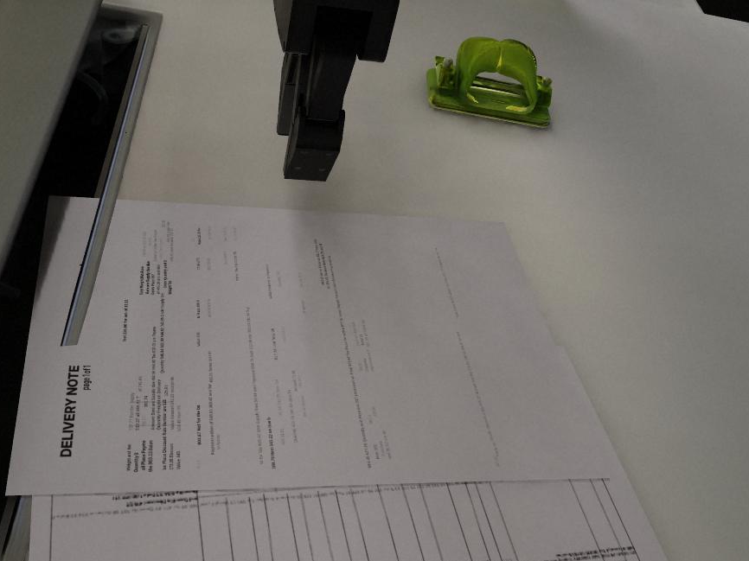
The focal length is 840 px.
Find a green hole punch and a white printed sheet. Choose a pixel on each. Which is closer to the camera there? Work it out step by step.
Green hole punch: pixel (534, 90), depth ≈ 66.6 cm
White printed sheet: pixel (358, 384), depth ≈ 45.5 cm
Depths: 45.5 < 66.6
Closer: white printed sheet
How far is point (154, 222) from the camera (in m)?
0.511
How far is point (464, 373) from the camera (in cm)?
47.5
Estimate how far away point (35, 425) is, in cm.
39.7
